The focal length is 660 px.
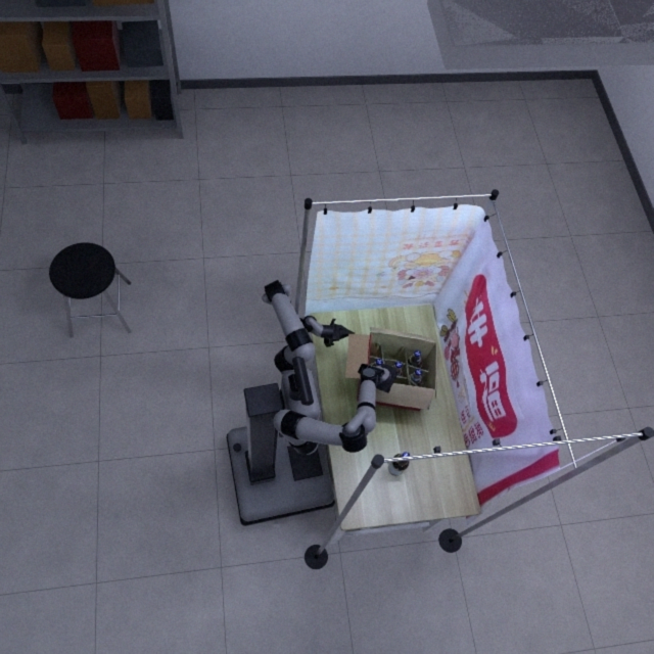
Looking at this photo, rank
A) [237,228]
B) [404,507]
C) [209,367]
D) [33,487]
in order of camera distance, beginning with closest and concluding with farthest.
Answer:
[404,507] < [33,487] < [209,367] < [237,228]

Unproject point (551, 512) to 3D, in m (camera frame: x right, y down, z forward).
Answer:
(1.209, 0.999, 3.552)

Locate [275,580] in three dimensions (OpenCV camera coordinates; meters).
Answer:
(-0.256, 1.262, 3.275)

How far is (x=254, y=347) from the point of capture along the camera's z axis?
3809 millimetres

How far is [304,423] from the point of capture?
7.342 feet

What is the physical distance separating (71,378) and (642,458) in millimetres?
3230

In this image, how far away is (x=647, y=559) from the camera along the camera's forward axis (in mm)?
3490

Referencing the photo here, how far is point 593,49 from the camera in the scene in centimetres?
107.4

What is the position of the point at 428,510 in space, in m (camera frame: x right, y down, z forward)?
(0.426, 0.768, 2.758)

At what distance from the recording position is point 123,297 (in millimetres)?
3870

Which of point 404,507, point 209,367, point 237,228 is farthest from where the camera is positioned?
point 237,228

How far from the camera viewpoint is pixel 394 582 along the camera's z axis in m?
3.323

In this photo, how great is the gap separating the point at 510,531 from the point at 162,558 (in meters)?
1.799

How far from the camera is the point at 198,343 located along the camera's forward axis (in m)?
3.788

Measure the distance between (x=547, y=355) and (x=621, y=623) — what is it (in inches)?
58.41

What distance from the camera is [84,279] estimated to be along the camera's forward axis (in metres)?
3.381

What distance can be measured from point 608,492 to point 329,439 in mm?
2173

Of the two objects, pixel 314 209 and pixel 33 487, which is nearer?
pixel 33 487

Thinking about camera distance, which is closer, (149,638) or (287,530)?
(149,638)

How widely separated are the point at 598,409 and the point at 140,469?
260.1 centimetres

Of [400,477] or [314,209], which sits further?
[314,209]

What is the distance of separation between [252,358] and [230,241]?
0.800 metres

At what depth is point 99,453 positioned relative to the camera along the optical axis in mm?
3467
